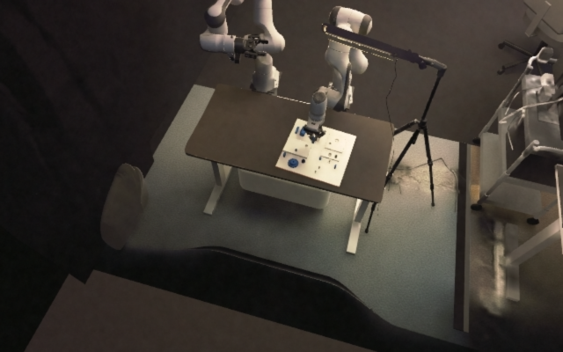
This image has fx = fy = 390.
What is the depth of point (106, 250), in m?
2.866
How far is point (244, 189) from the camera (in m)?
3.164
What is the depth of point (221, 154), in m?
2.314
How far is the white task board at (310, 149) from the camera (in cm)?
228.6
